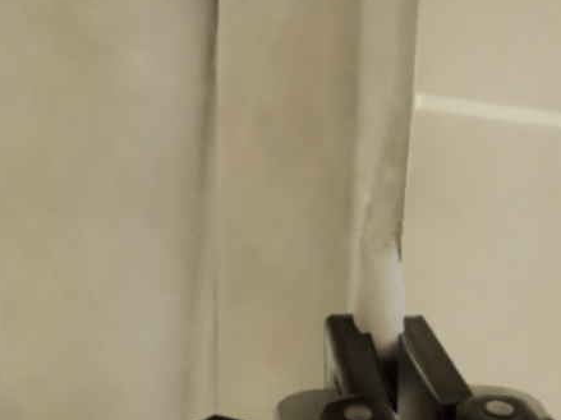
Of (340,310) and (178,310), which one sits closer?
(340,310)

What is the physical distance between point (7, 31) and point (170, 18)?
1.78 inches

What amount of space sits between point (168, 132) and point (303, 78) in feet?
0.161

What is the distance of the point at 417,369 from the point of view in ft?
0.464

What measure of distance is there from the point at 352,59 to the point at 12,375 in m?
0.143

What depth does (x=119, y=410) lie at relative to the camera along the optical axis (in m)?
0.262

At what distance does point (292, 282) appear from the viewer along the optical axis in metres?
0.229

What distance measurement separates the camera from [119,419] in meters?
0.263

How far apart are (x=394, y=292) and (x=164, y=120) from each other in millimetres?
109

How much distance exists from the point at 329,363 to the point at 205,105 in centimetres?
10.5

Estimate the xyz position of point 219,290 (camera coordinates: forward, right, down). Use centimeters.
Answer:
(24.5, -1.8, 2.4)

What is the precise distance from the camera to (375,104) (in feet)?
0.588

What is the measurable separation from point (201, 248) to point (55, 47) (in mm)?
71

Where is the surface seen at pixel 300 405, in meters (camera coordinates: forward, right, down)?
(0.136, 0.003, 0.031)

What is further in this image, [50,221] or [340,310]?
[50,221]

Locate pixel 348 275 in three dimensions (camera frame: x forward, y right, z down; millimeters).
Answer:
(211, 17, 16)

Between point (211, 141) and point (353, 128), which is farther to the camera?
point (211, 141)

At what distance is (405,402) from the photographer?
5.91 inches

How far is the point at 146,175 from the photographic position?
0.798 feet

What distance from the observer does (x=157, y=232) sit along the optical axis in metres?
0.248

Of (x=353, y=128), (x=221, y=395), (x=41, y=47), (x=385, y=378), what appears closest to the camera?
(x=385, y=378)

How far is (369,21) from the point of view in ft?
0.609

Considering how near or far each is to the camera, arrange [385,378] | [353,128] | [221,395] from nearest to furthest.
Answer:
[385,378] < [353,128] < [221,395]
